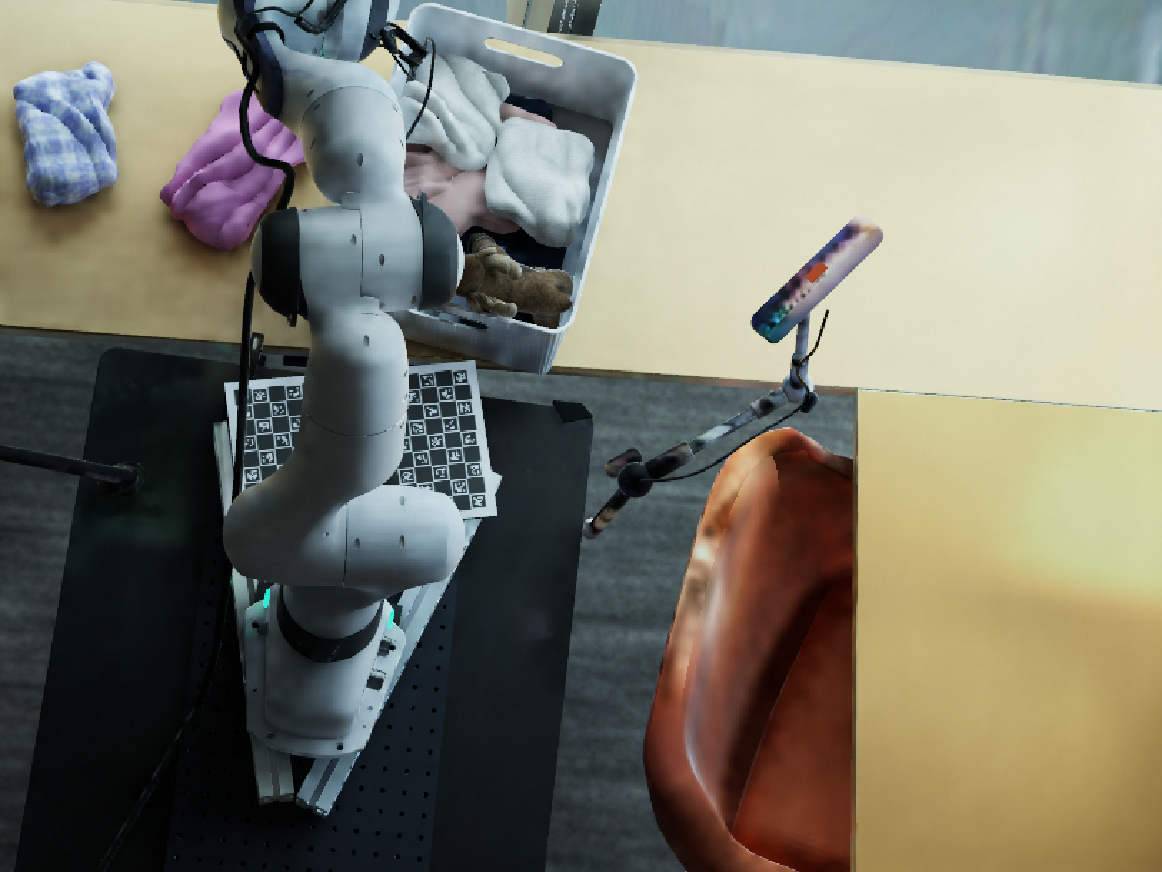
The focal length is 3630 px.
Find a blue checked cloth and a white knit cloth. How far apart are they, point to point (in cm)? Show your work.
Blue checked cloth: pixel (76, 112), depth: about 443.4 cm
White knit cloth: pixel (553, 180), depth: about 442.8 cm
Gap across the image: about 59.0 cm
Depth gap = 443.4 - 442.8 = 0.6 cm
Distance = sqrt(gap across the image^2 + depth gap^2) = sqrt(59.0^2 + 0.6^2) = 59.0 cm
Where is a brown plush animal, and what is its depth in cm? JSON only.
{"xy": [496, 279], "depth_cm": 431.0}
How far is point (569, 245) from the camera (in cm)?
445.6
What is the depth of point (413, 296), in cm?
375.4
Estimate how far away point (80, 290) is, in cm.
440.6
